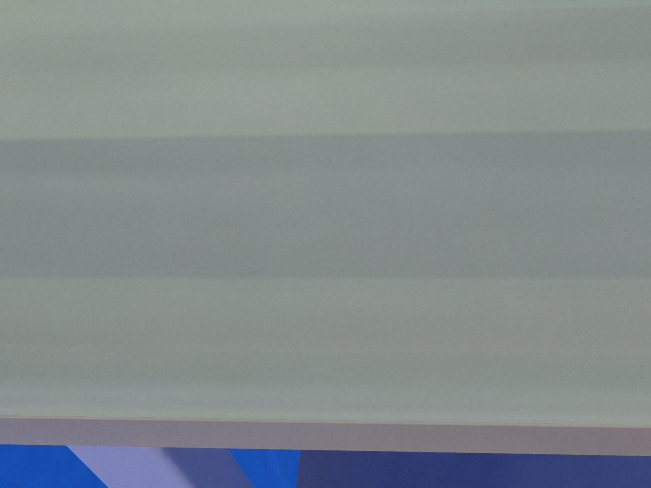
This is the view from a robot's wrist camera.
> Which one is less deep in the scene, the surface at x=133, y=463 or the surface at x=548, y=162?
The surface at x=548, y=162 is the nearer one.
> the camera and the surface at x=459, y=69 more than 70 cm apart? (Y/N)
N
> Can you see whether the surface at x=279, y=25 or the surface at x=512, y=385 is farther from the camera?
The surface at x=279, y=25 is further.
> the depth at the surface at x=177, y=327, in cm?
I'd estimate 29.9 cm.
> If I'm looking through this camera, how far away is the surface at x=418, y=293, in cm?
The depth is 29.2 cm.
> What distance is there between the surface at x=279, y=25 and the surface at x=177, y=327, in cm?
Estimated: 8.4 cm.
